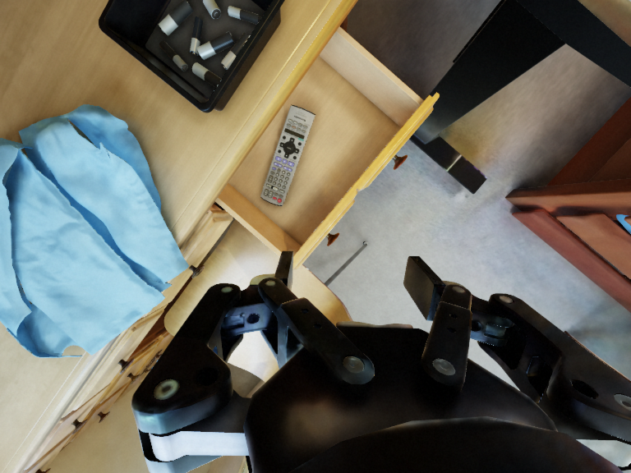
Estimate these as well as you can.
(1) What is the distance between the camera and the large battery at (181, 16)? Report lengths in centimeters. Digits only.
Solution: 33.9
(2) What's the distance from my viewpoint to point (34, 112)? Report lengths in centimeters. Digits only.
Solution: 38.8
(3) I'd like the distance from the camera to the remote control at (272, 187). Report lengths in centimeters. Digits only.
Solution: 52.9
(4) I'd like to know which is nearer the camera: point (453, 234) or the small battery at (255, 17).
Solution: small battery at (255, 17)
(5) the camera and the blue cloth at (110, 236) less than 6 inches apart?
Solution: No
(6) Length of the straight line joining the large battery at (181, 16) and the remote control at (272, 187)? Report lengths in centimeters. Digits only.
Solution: 28.3
